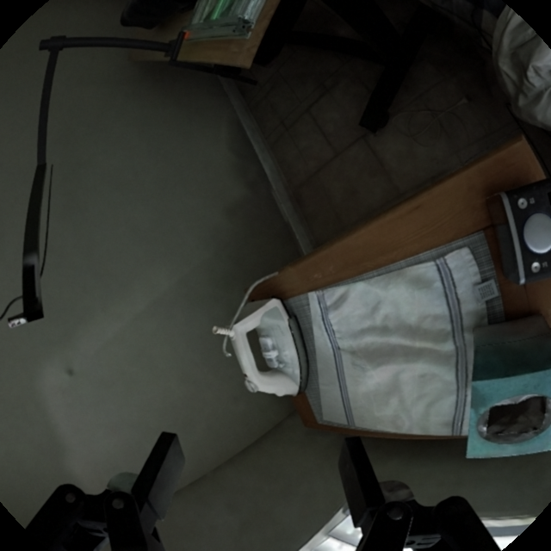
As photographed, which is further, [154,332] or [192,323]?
[192,323]

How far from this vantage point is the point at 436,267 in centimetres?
28.2

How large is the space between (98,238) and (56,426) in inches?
21.78

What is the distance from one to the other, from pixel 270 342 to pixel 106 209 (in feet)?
2.118

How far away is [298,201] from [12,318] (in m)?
1.198

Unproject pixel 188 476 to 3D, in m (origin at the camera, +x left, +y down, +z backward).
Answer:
(0.256, 0.596, -0.525)

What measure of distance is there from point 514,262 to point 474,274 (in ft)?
0.257

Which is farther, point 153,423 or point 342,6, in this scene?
point 153,423

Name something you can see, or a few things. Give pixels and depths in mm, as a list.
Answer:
- white iron (275, 331): 489 mm
- woven mat (483, 256): 233 mm
- towel (393, 362): 361 mm

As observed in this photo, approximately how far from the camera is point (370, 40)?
42.3 cm

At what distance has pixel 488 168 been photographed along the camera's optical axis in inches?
7.88

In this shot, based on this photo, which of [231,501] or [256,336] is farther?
[256,336]

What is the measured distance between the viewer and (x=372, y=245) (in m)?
0.352

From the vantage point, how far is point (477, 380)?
0.158 meters

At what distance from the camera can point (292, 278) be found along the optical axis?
19.35 inches

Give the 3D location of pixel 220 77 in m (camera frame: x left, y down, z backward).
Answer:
(0.359, -1.299, -1.222)

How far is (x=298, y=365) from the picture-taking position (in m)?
0.487

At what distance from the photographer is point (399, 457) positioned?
0.378 metres
